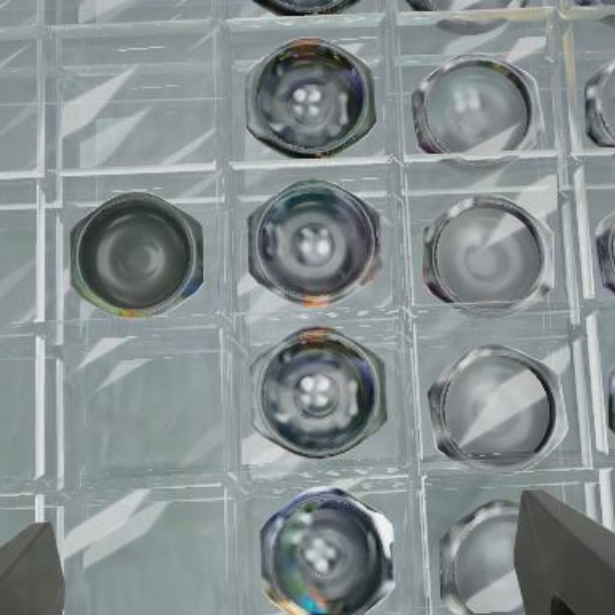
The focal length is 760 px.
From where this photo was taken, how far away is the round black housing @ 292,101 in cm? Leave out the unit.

31.4

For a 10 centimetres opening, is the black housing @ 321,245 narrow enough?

yes

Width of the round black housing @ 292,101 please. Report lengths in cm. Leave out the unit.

5.2

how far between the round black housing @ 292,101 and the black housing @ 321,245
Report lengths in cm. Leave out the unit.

6.1

